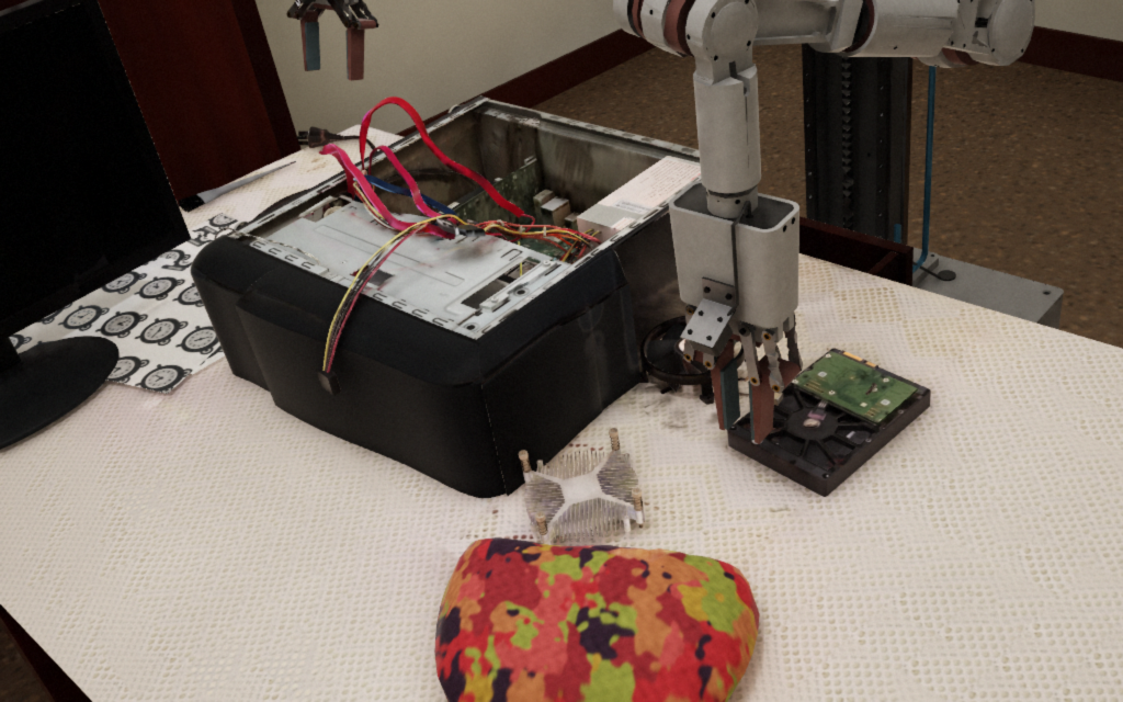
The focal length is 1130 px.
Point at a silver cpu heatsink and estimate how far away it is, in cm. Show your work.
Position in the image: (589, 502)
Opposite edges: (524, 501), (636, 476)
Span in pixels = √((636 - 524)² + (501 - 476)²) = 115 px
Physical span ≈ 9.1 cm
Depth = focal length × physical span / span in pixels = 1130 × 9.1 / 115 = 89.4 cm
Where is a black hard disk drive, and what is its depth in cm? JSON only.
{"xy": [817, 414], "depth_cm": 92.9}
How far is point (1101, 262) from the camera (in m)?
2.421
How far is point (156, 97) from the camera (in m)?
2.089
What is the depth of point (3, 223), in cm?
109.4
